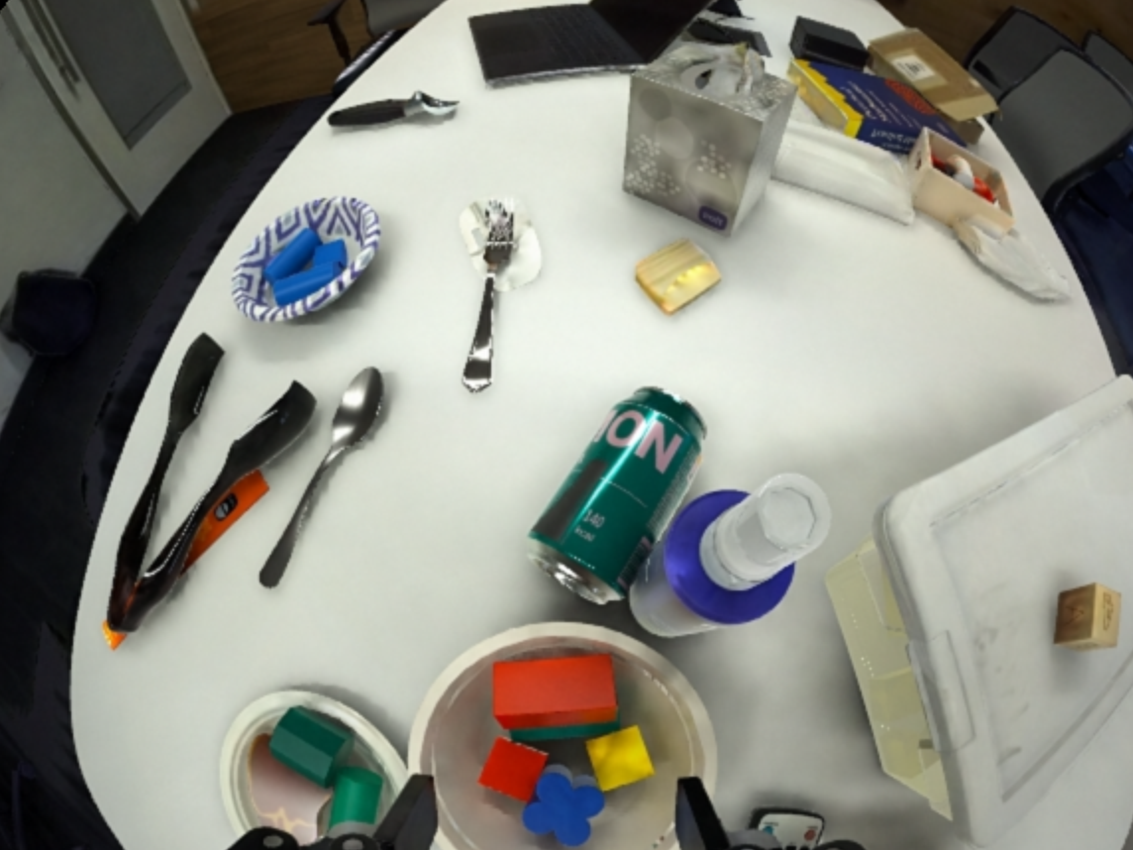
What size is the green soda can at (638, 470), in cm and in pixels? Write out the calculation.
Physical span ≈ 13.1 cm
Endpoints: (563, 584), (685, 400)
Span in pixels = √((685 − 563)² + (584 − 400)²) = 221 px
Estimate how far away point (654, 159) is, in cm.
39.1
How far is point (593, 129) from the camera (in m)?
0.495
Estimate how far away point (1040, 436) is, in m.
0.209
